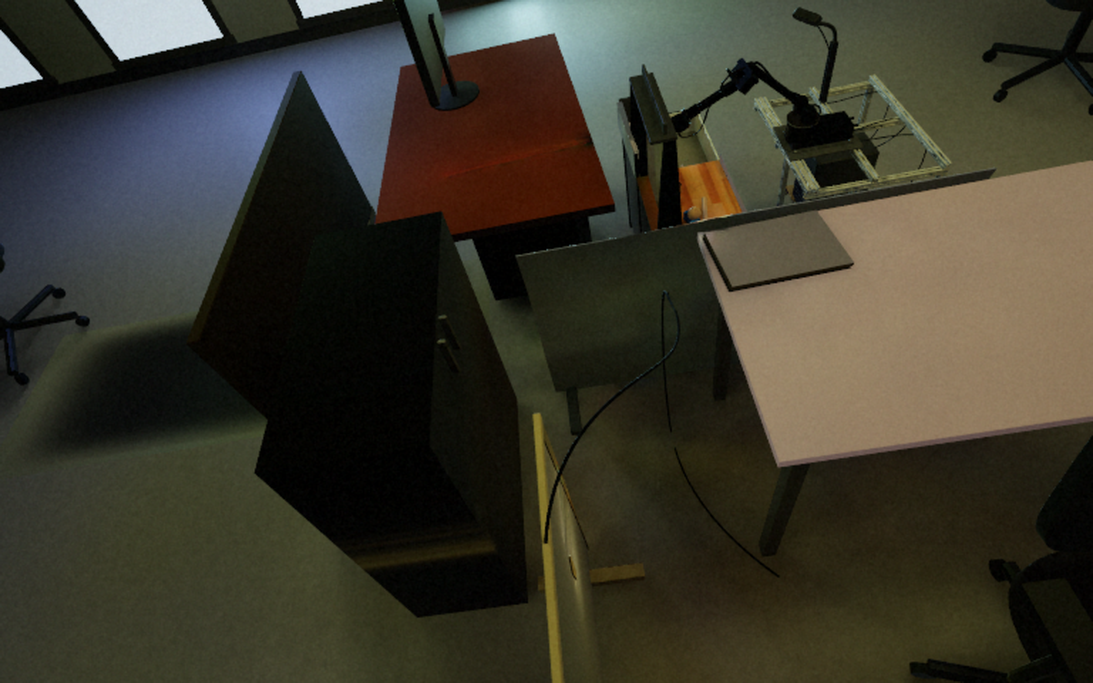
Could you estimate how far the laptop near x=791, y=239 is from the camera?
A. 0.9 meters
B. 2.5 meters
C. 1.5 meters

C

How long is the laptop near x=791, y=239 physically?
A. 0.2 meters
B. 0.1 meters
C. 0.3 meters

C

